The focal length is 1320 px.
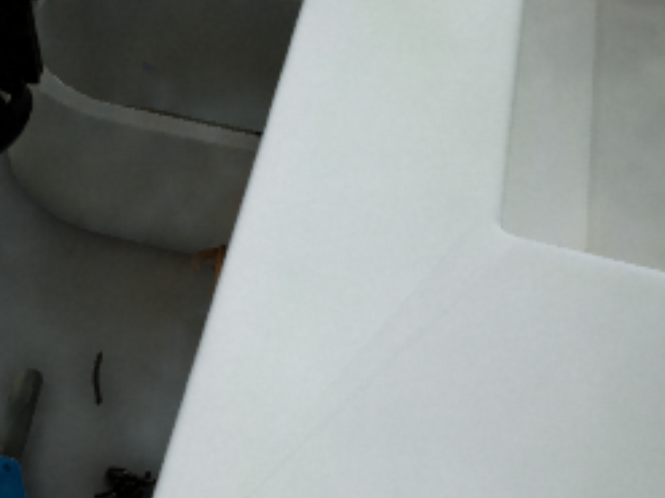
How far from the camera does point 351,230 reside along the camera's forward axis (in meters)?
0.26

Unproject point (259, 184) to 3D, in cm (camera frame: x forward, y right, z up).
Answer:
(26.1, -1.4, 1.3)

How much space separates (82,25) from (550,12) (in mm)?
309

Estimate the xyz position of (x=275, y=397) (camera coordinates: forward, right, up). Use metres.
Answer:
(0.227, -0.010, -0.025)

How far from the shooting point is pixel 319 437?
0.733ft

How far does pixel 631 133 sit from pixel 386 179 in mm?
238

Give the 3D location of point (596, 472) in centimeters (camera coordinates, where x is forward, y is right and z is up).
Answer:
(22.9, 4.4, -3.8)

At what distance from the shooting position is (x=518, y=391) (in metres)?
0.24

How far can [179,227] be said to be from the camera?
0.58m

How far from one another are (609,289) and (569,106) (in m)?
0.16

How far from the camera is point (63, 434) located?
51.4 cm

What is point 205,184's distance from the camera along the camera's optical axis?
558mm

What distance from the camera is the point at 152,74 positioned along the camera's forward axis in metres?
0.66

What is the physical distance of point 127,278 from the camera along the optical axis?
574 mm

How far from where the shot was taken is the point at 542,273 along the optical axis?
0.849 feet
